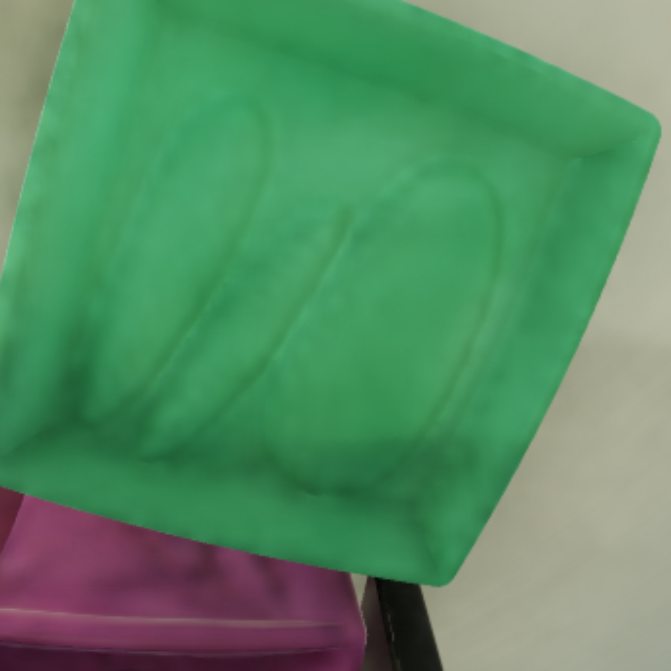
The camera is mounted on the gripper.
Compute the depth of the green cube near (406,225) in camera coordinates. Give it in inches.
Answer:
2.4 in
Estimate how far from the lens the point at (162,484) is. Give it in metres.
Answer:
0.067 m
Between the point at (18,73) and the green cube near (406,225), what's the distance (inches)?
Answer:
2.9 in
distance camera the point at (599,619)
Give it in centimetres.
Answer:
16.4 cm
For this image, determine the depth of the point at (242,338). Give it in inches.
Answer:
2.5 in
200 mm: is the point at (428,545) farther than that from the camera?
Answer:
no
